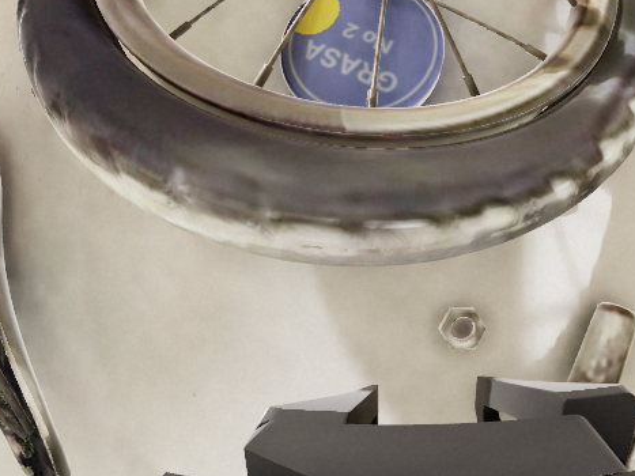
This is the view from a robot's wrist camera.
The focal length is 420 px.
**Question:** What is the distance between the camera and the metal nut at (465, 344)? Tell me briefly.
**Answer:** Roughly 0.174 m from the viewpoint.

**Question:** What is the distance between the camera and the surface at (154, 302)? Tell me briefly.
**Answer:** Roughly 0.211 m from the viewpoint.

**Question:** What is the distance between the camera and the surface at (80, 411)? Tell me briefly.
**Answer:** Roughly 0.225 m from the viewpoint.

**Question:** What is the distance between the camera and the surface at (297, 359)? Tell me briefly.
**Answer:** Roughly 0.197 m from the viewpoint.

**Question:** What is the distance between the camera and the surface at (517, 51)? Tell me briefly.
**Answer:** Roughly 0.175 m from the viewpoint.

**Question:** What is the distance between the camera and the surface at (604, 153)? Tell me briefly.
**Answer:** Roughly 0.113 m from the viewpoint.

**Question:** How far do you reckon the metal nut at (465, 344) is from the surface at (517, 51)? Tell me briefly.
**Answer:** My estimate is 0.143 m.

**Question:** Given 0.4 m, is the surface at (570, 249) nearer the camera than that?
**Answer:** Yes

